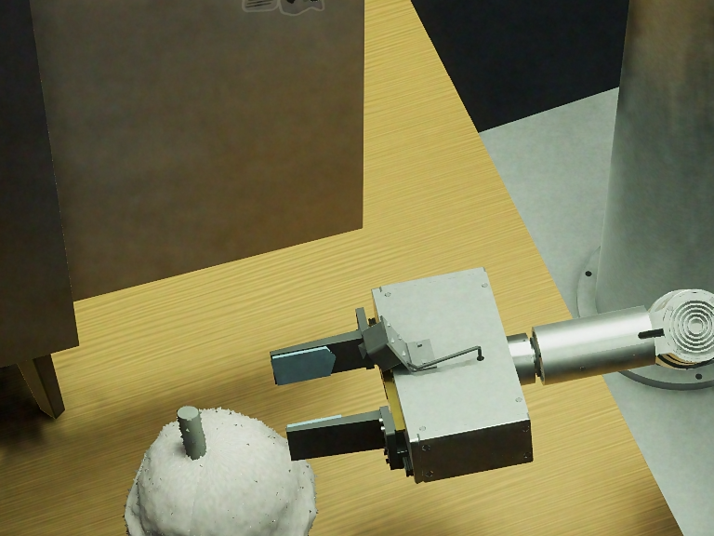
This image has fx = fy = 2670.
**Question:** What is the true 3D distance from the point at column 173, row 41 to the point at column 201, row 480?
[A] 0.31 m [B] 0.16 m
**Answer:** [A] 0.31 m

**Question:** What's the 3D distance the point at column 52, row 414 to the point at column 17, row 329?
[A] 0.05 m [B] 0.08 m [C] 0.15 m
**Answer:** [C] 0.15 m

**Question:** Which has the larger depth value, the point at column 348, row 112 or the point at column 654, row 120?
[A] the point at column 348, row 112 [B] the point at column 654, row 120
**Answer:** [B] the point at column 654, row 120

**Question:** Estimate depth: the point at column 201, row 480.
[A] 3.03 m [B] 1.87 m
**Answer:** [B] 1.87 m

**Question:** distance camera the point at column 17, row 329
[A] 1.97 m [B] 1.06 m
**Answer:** [A] 1.97 m

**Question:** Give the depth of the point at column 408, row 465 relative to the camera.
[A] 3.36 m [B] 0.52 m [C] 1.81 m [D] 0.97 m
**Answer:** [C] 1.81 m

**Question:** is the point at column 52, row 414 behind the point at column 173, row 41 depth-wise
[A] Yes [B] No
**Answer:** [A] Yes

